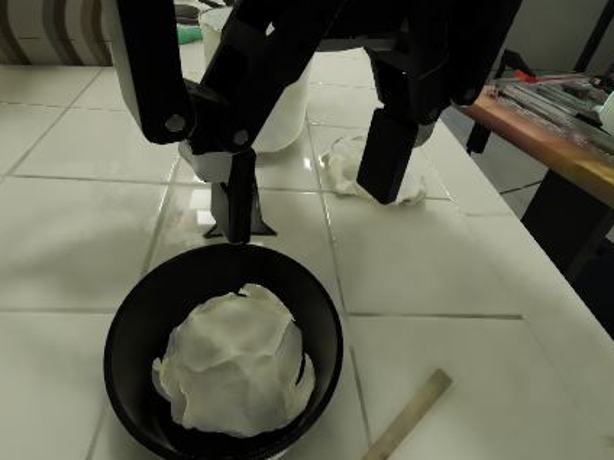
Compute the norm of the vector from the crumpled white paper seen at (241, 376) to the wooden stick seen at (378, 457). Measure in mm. roughly 68mm
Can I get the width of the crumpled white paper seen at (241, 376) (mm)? roughly 60mm
